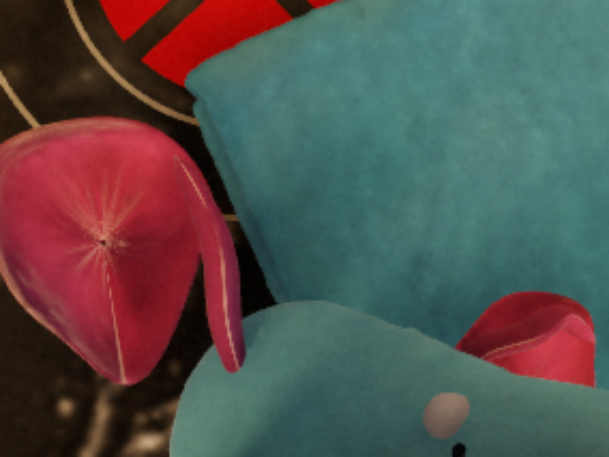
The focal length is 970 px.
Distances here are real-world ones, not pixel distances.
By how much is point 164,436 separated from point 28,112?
0.187 feet

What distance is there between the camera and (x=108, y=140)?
0.348 feet

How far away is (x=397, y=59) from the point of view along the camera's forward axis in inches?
6.15

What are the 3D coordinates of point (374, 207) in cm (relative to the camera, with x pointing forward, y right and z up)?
(15.4, 1.1, 0.3)

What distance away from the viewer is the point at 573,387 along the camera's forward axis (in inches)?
3.43

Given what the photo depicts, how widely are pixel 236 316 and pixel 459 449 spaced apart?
28mm

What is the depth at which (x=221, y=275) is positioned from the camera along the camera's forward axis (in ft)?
0.34

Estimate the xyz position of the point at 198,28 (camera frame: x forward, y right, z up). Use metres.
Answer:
(0.161, -0.018, 0.033)

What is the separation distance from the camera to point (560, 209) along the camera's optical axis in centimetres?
15.7

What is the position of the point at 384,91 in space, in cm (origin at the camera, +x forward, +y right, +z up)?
(15.6, 1.3, 2.2)

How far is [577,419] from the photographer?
0.270 ft

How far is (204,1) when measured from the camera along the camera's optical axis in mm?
161

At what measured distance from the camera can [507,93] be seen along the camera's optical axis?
157 mm

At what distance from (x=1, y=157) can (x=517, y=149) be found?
86mm

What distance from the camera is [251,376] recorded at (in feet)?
0.33
